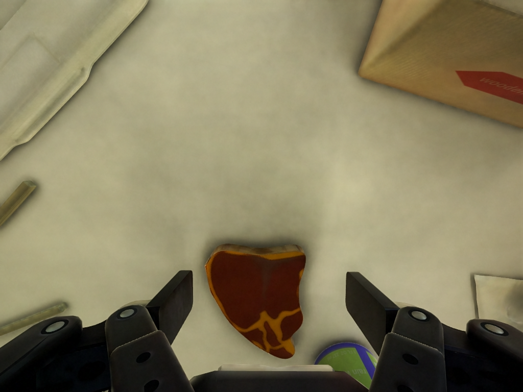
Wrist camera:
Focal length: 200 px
The along-axis distance from the fingertips to the wooden chopstick located at (12, 327) works out to 13 millimetres.
Relative to the gripper's fingertips, pixel (268, 308) is positioned 1 millimetre right, 25 millimetres down and 8 millimetres forward.
From the end effector fingertips to pixel (474, 234) it is 146 millimetres.
The wooden chopstick located at (12, 327) lies to the gripper's left.
The side of the gripper that pixel (285, 248) is on is the right.
To line up on the wooden chopstick located at (12, 327), the camera view shows the gripper should go down.
Moving straight along its axis, the tool tip reaches the level of pixel (285, 248) after 8 millimetres.
